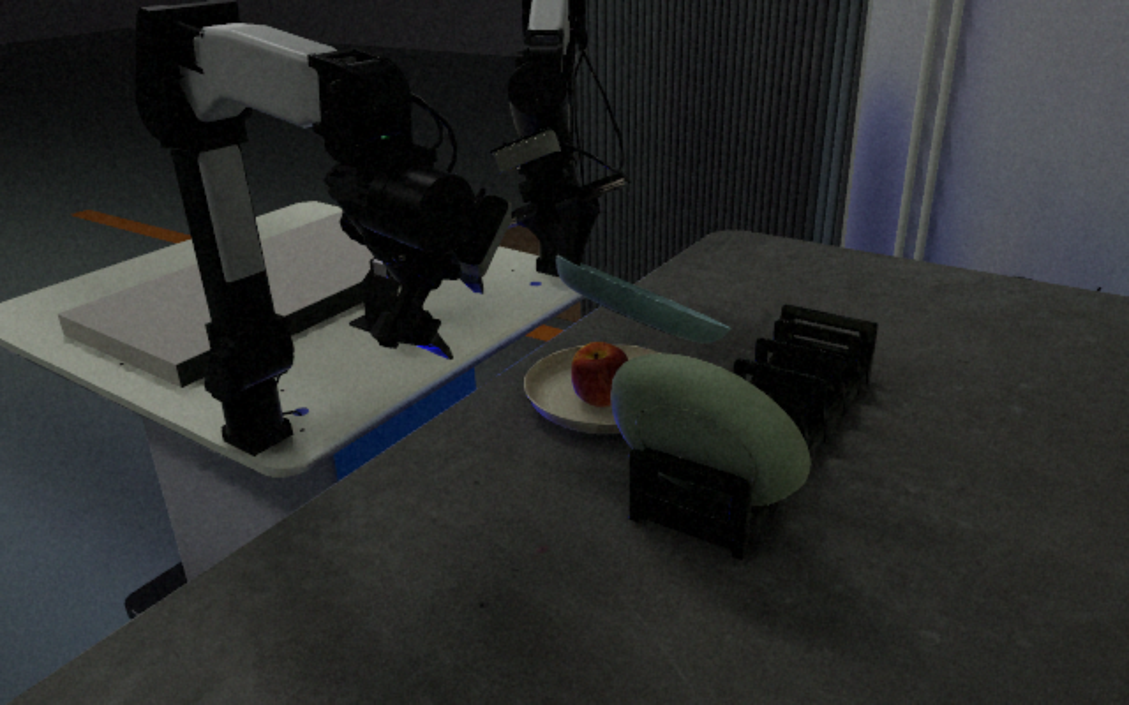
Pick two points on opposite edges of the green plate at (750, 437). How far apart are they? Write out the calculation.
Real span ~ 18.7 cm
Edge pixels: (614, 378), (809, 470)
Span in the image = sqrt((809 - 614)**2 + (470 - 378)**2) = 216 px
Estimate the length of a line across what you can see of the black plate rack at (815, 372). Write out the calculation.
Real span ~ 12.7 cm
Edge pixels: (774, 331), (851, 398)
Span in the image = sqrt((851 - 774)**2 + (398 - 331)**2) = 102 px
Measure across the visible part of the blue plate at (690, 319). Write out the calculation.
Real span ~ 17.6 cm
Edge pixels: (557, 270), (720, 338)
Span in the image = sqrt((720 - 557)**2 + (338 - 270)**2) = 177 px
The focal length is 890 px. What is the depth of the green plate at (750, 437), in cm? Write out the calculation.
Depth = focal length * real span / span in the image = 890 * 18.7 / 216 = 77.1 cm
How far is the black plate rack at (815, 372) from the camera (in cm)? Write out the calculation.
Depth = focal length * real span / span in the image = 890 * 12.7 / 102 = 110.8 cm
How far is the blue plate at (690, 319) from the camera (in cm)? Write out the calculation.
Depth = focal length * real span / span in the image = 890 * 17.6 / 177 = 88.5 cm
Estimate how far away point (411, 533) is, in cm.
85.7
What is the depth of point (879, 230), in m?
2.149
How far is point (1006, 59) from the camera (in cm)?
185.9
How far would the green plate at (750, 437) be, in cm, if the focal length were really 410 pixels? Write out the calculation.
Depth = focal length * real span / span in the image = 410 * 18.7 / 216 = 35.5 cm
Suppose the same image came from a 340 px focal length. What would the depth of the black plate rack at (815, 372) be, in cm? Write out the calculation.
Depth = focal length * real span / span in the image = 340 * 12.7 / 102 = 42.3 cm
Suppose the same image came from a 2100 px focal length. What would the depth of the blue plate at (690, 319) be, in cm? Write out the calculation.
Depth = focal length * real span / span in the image = 2100 * 17.6 / 177 = 208.8 cm
